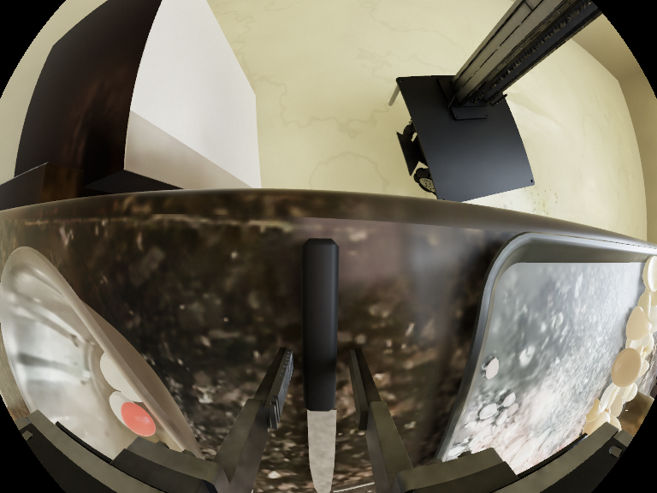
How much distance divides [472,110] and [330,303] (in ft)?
3.176

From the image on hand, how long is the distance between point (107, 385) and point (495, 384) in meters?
0.311

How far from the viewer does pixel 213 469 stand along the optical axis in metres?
0.034

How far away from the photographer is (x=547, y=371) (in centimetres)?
13.0

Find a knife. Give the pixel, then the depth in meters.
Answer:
(313, 312), 0.121 meters

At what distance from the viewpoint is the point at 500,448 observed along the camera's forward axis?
129 mm

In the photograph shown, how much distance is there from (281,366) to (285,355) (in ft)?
0.041

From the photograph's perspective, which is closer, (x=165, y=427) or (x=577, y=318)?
(x=165, y=427)

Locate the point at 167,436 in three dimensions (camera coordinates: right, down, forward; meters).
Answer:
(-0.131, 0.155, 0.129)

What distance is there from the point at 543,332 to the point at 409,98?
2.802 feet

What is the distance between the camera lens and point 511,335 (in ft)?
0.420

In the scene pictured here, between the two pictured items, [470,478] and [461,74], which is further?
[461,74]

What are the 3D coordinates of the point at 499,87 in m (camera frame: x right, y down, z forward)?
(0.571, -0.531, 0.571)

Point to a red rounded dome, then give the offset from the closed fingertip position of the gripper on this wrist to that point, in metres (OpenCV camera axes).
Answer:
[139, 420], offset (-0.139, 0.069, -0.015)

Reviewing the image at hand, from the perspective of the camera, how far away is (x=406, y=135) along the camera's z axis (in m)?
0.948

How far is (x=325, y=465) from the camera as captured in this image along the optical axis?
13.1 cm

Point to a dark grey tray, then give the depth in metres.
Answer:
(571, 315), 0.128 metres

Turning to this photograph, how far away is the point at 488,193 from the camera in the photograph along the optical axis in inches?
29.52

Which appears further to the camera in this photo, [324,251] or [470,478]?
[324,251]

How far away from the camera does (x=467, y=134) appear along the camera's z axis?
74.1 centimetres
